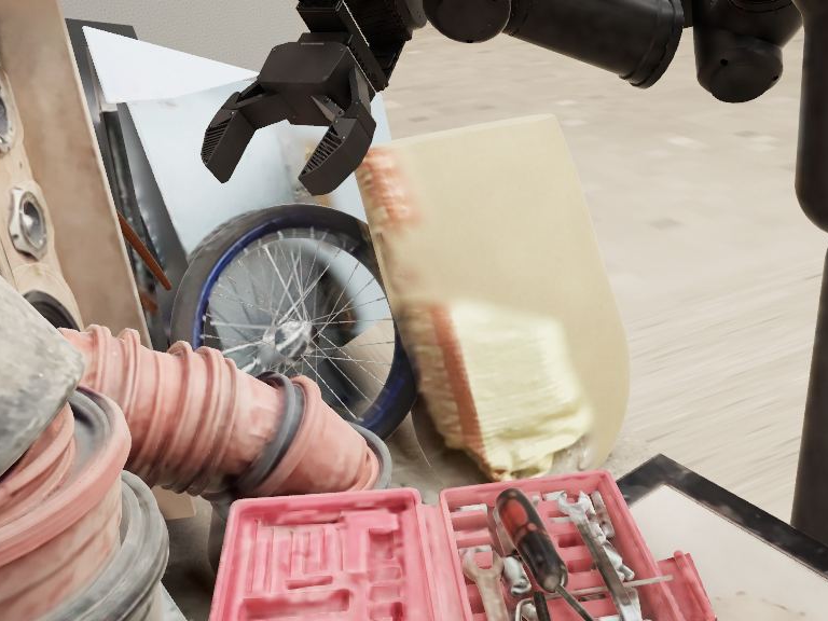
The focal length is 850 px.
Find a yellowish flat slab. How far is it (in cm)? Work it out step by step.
Pixel: (463, 216)
Edge pixels: (397, 327), (608, 277)
Span in pixels = √((608 - 397)² + (327 - 277)²) = 217 px
Actual span ≈ 40.7 cm
Distance from the camera = focal length · actual span / span in pixels = 850 · 40.7 / 217 = 159.4 cm
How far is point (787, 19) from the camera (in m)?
0.72
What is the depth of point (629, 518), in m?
0.54
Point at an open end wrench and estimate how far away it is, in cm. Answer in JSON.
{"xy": [492, 578], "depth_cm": 50.2}
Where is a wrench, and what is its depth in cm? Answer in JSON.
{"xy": [583, 522], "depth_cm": 53.9}
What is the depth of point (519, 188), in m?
1.55
